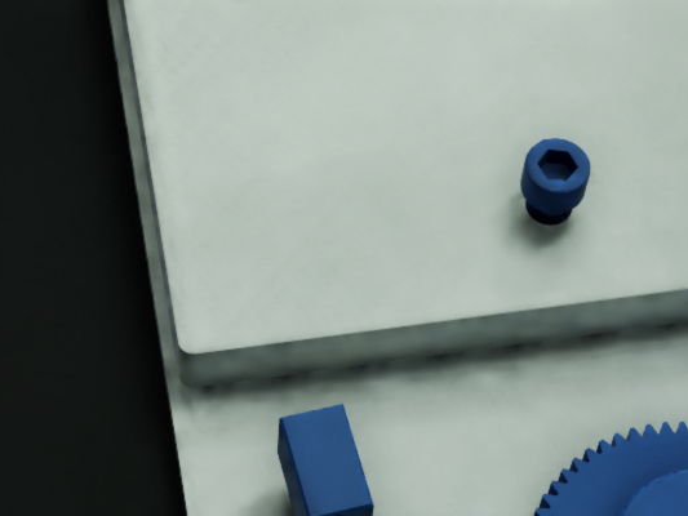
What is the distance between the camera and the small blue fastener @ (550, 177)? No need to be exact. 44 cm
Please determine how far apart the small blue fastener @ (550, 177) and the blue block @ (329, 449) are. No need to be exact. 7 cm
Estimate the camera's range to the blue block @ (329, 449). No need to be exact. 41 cm
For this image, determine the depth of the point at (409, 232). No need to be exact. 44 cm
